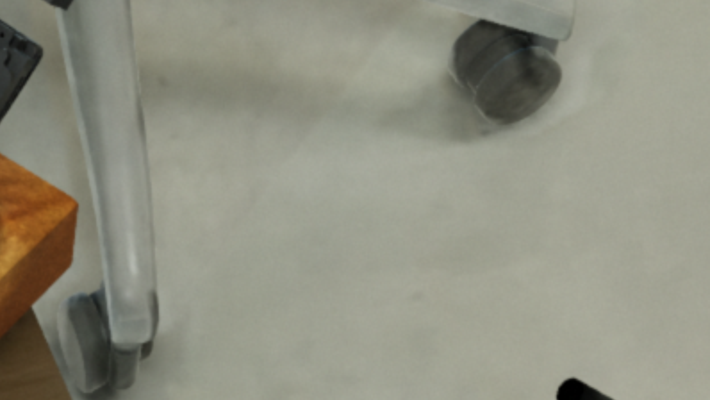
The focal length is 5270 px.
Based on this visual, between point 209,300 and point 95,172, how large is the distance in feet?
0.460

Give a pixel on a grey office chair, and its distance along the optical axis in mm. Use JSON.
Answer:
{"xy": [503, 56], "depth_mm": 3506}

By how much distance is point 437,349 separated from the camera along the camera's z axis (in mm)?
3426

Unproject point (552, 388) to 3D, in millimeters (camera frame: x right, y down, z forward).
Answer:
(128, 122, 3417)

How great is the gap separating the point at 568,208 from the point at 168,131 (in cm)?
27.1

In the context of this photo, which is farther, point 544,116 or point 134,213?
point 544,116

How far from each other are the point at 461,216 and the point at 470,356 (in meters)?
0.112

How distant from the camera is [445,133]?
353.1 centimetres

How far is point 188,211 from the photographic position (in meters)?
3.470

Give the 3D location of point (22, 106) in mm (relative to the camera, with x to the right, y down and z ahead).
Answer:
(-222, -62, 3507)

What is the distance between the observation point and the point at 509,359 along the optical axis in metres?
3.427

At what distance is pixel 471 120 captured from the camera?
3.540m

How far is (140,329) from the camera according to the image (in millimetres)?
3308

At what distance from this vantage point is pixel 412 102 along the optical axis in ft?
11.626

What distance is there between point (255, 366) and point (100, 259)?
0.422ft

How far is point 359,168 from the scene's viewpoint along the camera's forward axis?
3.506 metres
